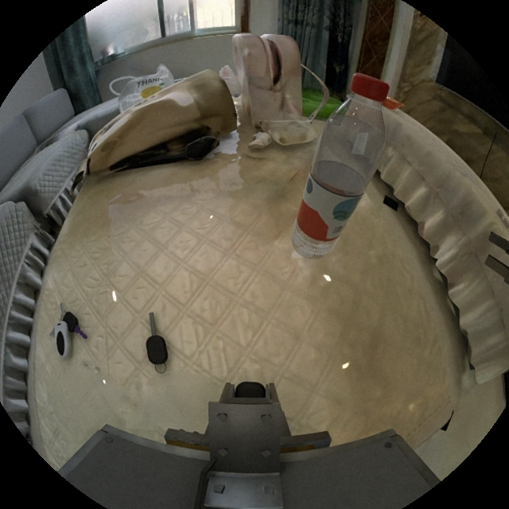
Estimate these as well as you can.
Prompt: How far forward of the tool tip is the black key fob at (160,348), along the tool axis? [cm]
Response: 5.3cm ahead.

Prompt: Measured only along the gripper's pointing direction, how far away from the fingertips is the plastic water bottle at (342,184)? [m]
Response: Estimated 0.008m.

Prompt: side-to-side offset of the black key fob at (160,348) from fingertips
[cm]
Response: 10.4cm left, approximately.

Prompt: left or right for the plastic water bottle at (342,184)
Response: My answer: right.

